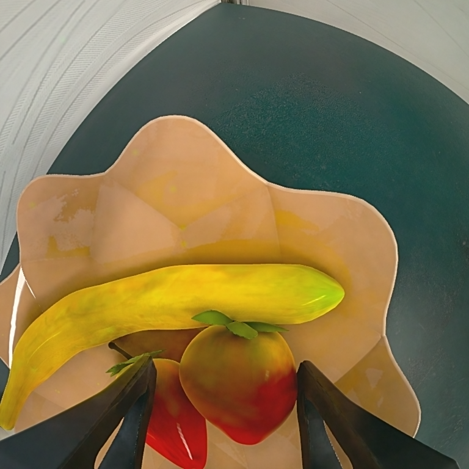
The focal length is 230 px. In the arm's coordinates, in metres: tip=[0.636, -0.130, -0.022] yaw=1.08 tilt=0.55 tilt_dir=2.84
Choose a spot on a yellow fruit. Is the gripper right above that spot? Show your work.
Yellow fruit: at (249, 294)
Where the gripper would land: (234, 351)
Offset right in the picture ≈ 0.008 m
Offset up in the picture ≈ 0.036 m
Picture right, in the arm's axes = (cos(yaw), sin(yaw)) = (cos(1.08), sin(1.08)) = (0.471, 0.882)
Picture up, in the arm's axes = (-sin(yaw), cos(yaw)) = (-0.882, 0.471)
Move = offset right × picture right + offset up × picture up = 0.008 × (0.471, 0.882) + 0.036 × (-0.882, 0.471) = (-0.028, 0.024) m
Target = tip + move = (0.636, -0.130) + (-0.028, 0.024) = (0.608, -0.106) m
Distance to move = √((-0.028)² + 0.024²) = 0.037 m
Lined up (within 0.02 m)? 0.037 ≥ 0.02, so no
